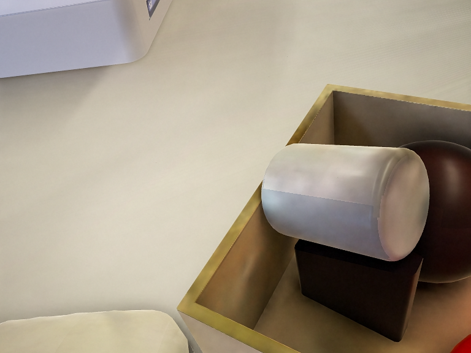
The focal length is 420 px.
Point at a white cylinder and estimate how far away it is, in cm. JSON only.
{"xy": [365, 182], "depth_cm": 11.9}
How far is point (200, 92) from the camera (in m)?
0.32
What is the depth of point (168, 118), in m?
0.30
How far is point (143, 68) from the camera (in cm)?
35.8
